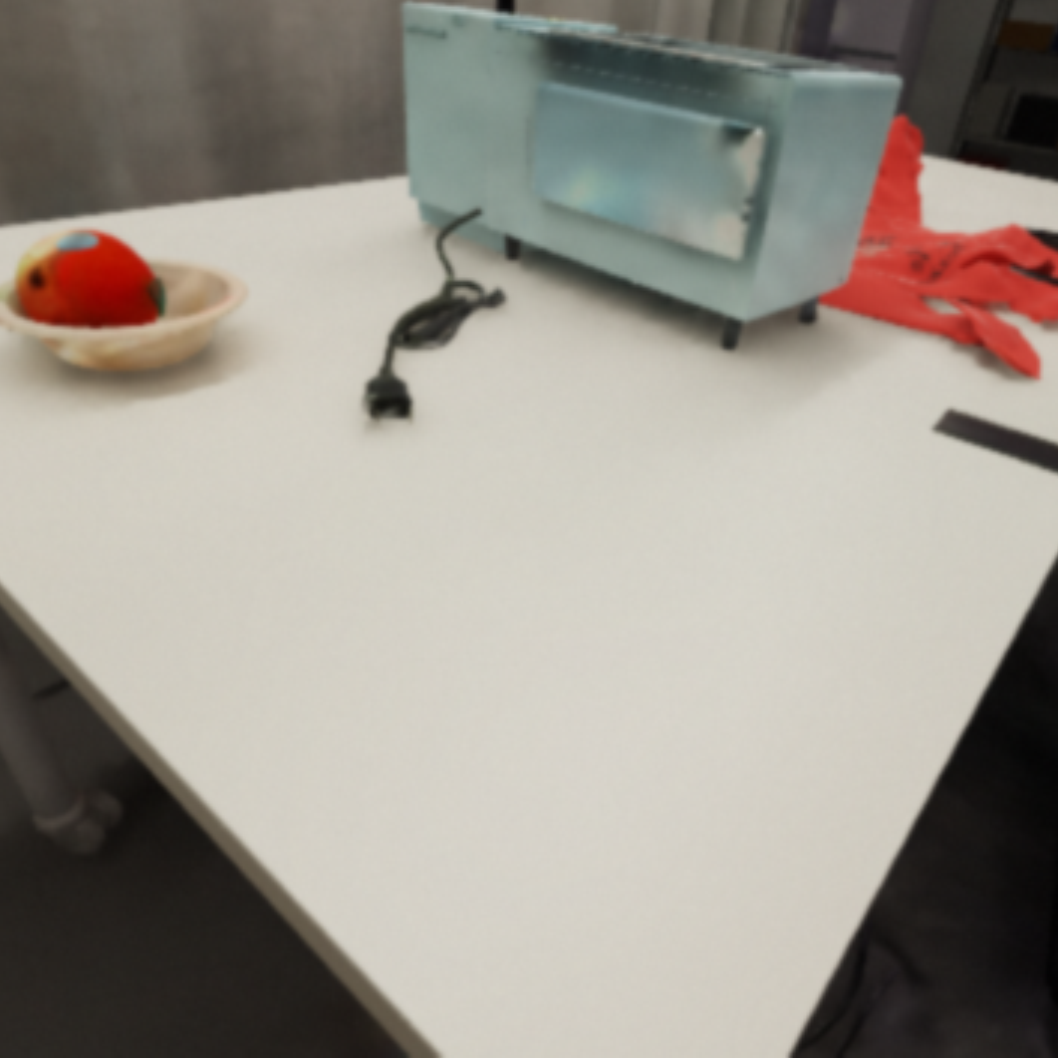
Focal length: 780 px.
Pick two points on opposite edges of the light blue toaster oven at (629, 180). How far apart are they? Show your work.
Actual size ≈ 47.3 cm
Edge pixels: (406, 141), (863, 221)
Size in pixels = √((863 − 406)² + (221 − 141)²) = 464 px
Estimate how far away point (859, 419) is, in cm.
57.2
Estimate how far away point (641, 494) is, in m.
0.461
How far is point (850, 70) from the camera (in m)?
0.615
